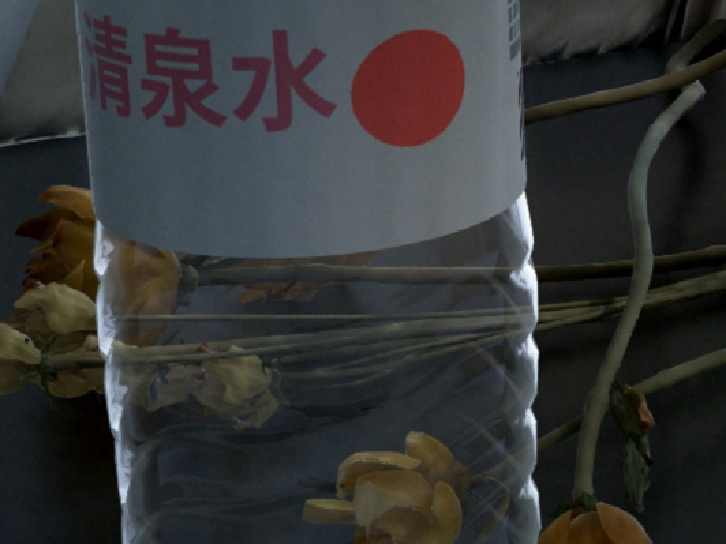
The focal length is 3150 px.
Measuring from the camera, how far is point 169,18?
0.426 meters

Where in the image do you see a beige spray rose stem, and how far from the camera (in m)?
[53,319], 0.616 m

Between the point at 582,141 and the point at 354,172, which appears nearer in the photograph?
the point at 354,172

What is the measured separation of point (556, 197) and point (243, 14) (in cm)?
36.4

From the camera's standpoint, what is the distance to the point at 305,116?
426 millimetres

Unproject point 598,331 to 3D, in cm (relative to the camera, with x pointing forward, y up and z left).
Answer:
(68.4, -1.3, -5.1)

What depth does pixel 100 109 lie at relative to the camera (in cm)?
44.3

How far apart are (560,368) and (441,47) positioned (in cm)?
24.1

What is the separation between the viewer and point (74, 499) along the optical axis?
2.001 ft

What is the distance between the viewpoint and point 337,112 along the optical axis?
42.6 centimetres

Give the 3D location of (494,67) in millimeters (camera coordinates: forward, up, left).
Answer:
(440, 29, -18)

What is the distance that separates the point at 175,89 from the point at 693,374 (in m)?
0.221

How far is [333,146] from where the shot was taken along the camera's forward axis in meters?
0.427

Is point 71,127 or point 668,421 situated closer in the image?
point 668,421

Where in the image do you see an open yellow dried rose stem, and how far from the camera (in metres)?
(689,371), 0.624 metres

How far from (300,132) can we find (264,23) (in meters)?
0.016

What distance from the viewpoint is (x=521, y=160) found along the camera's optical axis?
0.454 meters

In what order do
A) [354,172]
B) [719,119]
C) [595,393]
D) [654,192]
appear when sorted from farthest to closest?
[719,119] → [654,192] → [595,393] → [354,172]

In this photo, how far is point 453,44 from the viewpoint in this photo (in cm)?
43.1
